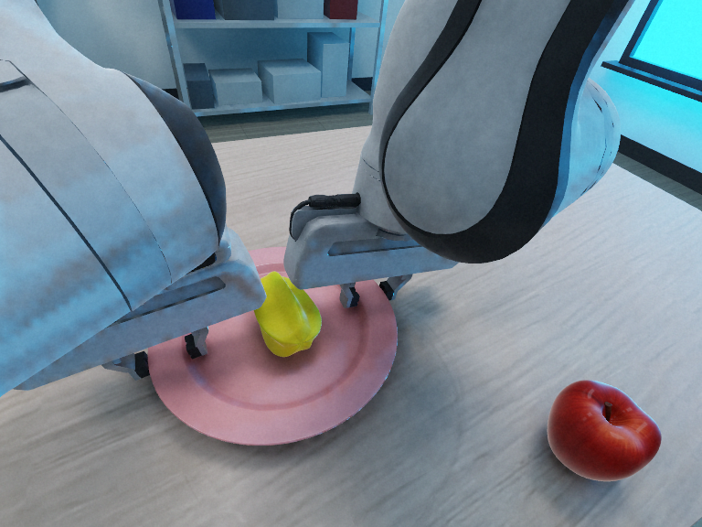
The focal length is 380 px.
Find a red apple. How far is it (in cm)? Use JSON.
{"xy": [599, 413], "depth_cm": 29.2}
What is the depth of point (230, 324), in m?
0.40
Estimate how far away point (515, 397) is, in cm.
37.7
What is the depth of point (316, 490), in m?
0.30
